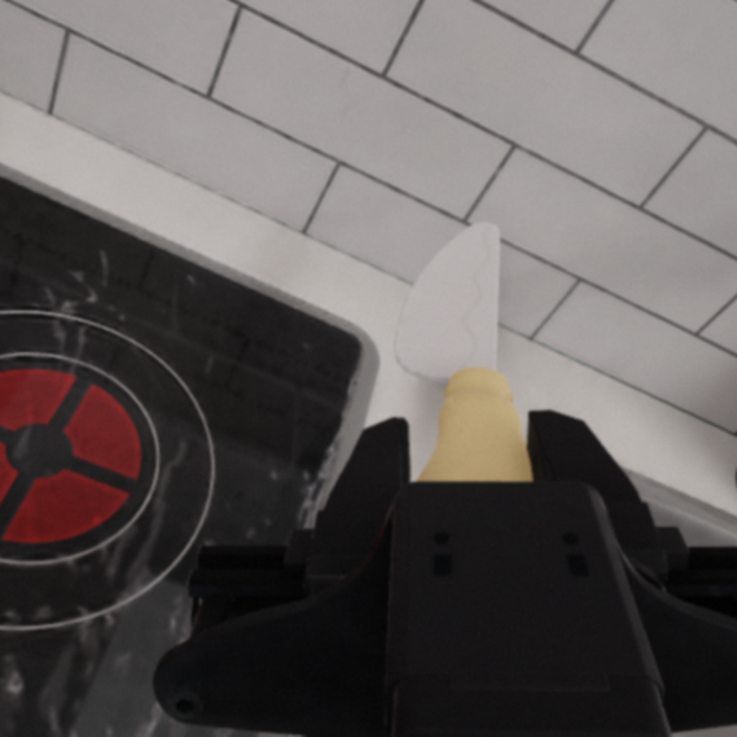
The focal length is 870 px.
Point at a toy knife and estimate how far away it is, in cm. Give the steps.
Position in the image: (465, 320)
Edges: (400, 366), (495, 353)
Span in the image = √((495 - 400)² + (366 - 353)²) = 96 px
Actual span ≈ 2.5 cm
Depth = focal length × actual span / span in the image = 870 × 2.5 / 96 = 22.7 cm
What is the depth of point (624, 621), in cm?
9.5
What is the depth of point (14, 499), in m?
0.21
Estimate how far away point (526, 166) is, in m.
0.30
